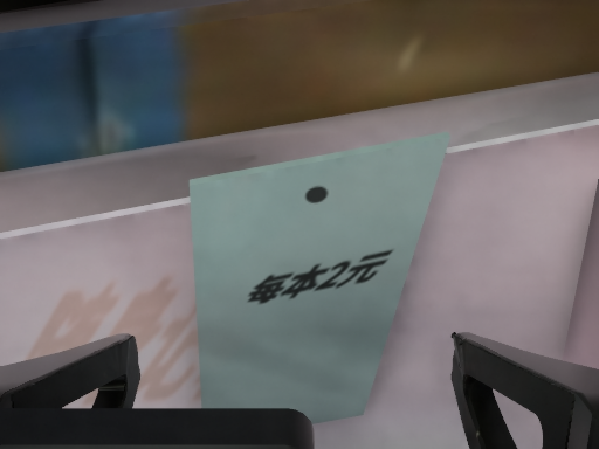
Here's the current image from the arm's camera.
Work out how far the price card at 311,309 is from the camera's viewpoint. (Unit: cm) Roughly 19.1 cm from the viewpoint.
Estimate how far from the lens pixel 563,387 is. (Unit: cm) Depth: 10.7 cm.
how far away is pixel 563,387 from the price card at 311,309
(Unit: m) Roughly 0.093 m.
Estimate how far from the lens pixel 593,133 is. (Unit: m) Close to 0.216 m.
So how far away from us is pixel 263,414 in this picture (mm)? About 94 mm.
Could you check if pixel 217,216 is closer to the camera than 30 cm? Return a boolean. True
